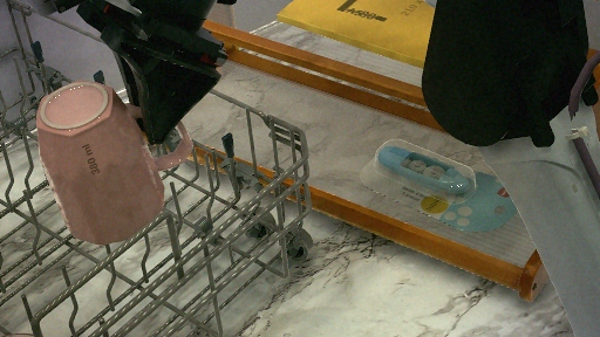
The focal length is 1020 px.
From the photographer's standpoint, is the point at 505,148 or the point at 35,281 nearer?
the point at 505,148

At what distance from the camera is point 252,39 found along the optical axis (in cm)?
101.8

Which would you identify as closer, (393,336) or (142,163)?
(142,163)

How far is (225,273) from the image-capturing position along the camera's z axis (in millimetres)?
947

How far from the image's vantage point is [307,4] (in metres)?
1.047

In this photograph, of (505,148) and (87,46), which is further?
(87,46)

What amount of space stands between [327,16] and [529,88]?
0.453 m

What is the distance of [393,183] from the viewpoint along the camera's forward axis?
40.92 inches

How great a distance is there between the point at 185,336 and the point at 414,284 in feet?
0.717

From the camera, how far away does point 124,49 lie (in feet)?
2.454

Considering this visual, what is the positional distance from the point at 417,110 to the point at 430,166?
108mm

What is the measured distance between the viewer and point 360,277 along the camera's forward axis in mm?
974

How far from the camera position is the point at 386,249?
100.1cm

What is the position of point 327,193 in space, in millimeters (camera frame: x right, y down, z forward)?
(28, 25, 1028)

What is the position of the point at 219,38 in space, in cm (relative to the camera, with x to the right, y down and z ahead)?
(-8.1, -13.2, 103.0)

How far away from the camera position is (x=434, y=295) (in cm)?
94.9

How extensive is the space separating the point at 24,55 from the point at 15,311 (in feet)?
1.069
